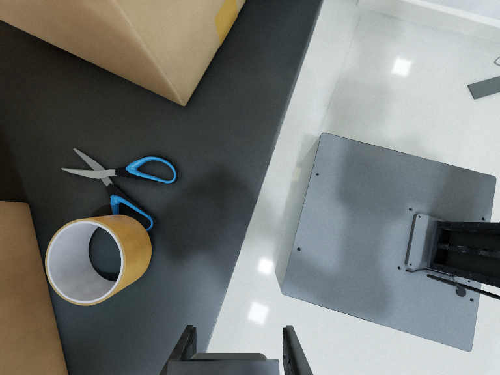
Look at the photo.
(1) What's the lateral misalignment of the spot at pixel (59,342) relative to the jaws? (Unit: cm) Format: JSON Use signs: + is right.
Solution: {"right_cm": -21.9}
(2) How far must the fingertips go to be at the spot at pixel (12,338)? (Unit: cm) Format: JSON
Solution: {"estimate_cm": 25.1}
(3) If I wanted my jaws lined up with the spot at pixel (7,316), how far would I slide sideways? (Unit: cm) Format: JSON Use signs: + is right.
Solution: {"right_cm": -23.8}
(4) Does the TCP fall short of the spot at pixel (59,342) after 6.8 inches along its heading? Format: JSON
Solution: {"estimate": false}
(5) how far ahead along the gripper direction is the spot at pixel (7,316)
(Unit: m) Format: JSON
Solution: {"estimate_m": 0.088}
